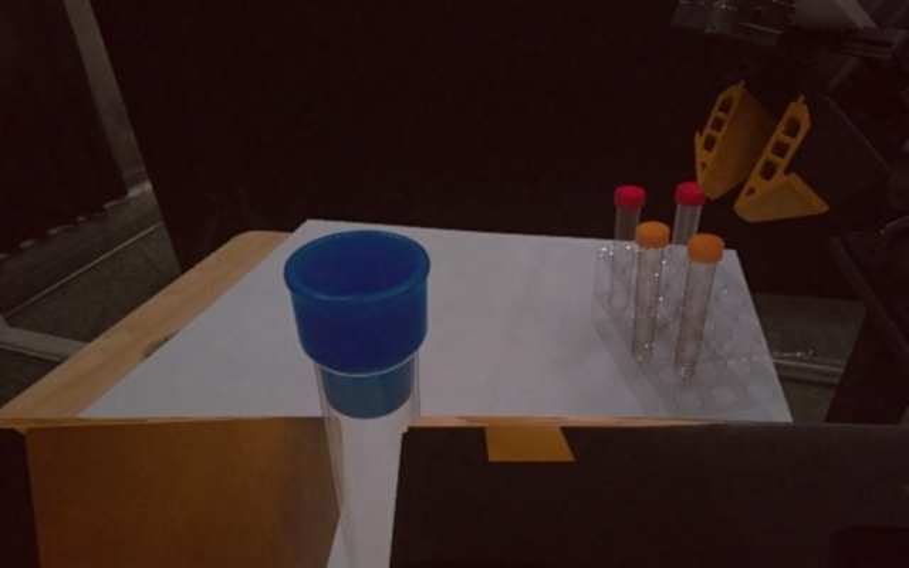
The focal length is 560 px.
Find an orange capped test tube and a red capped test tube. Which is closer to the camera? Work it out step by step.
Orange capped test tube: pixel (645, 273), depth ≈ 38.1 cm
Red capped test tube: pixel (627, 239), depth ≈ 42.0 cm
Compare the depths: 38.1 < 42.0
Answer: orange capped test tube
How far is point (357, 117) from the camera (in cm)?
149.2
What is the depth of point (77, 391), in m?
0.472
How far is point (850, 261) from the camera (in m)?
0.537
